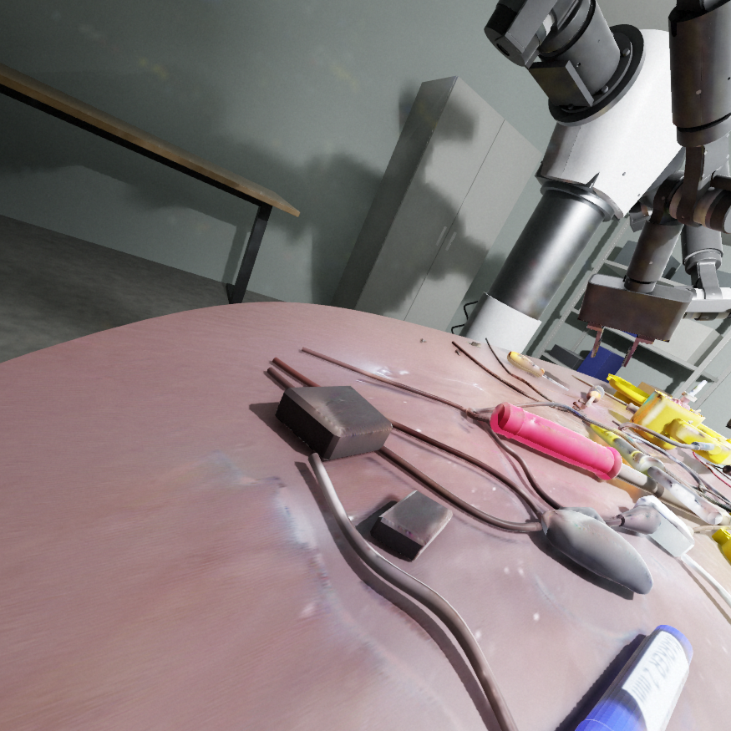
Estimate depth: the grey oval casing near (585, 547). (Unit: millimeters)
199 mm

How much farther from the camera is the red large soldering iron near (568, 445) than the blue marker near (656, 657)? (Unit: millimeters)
182 mm

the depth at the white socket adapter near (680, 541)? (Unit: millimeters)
266 mm

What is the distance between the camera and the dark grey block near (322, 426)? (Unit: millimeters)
194 mm

